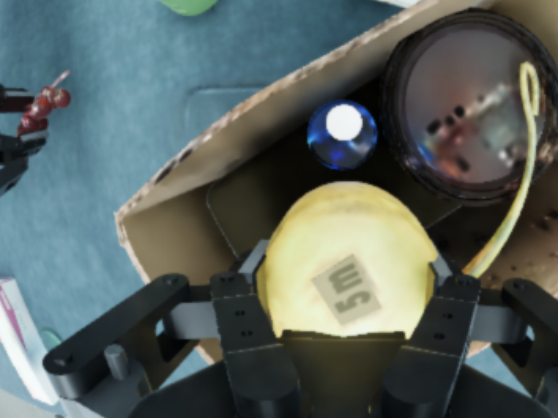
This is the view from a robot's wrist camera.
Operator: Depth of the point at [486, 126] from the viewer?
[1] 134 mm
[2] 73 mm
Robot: 1
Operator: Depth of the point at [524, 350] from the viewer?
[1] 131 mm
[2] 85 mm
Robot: 2
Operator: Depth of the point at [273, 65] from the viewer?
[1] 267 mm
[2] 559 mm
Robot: 1
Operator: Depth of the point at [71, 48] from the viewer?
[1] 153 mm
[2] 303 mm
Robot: 2
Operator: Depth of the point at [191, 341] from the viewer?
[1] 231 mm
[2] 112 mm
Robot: 2
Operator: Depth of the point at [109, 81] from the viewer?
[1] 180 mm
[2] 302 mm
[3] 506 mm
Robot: 2
